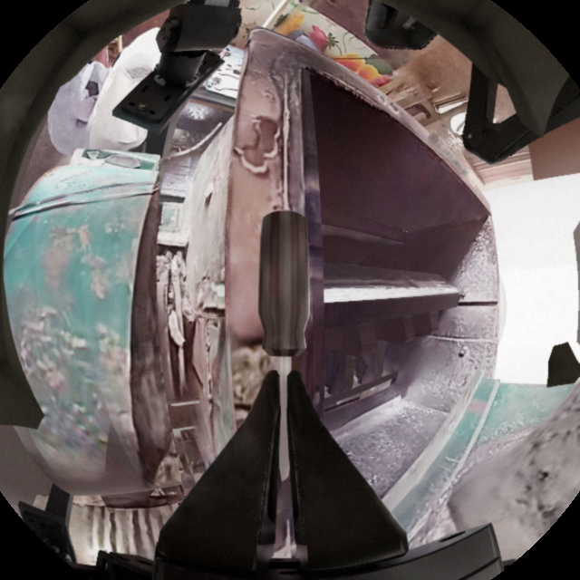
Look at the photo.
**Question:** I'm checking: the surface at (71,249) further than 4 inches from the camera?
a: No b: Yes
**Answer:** b: Yes

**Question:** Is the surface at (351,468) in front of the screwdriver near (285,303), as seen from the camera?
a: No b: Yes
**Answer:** b: Yes

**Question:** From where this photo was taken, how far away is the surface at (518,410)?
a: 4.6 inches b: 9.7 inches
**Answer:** b: 9.7 inches

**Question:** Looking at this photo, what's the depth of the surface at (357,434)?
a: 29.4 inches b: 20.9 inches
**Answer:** b: 20.9 inches

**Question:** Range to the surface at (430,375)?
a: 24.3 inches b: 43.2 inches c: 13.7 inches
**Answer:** a: 24.3 inches

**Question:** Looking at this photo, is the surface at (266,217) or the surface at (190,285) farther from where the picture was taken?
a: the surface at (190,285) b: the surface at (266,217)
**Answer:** a: the surface at (190,285)

